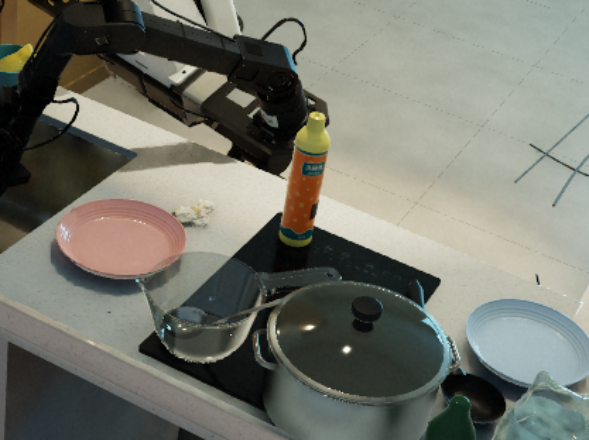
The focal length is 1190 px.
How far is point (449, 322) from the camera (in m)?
1.836
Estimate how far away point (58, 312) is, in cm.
170.0
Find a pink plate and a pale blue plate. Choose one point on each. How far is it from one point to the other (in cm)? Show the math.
Pink plate: at (154, 231), depth ≈ 189.6 cm
Pale blue plate: at (544, 332), depth ≈ 184.7 cm
Offset in the image plane ≈ 62.9 cm
Depth offset = 189.6 − 184.7 = 4.9 cm
Straight-line distance = √(offset in the image plane² + depth offset²) = √(62.9² + 4.9²) = 63.1 cm
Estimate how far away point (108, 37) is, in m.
1.946
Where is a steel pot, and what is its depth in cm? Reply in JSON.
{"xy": [410, 423], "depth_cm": 153.5}
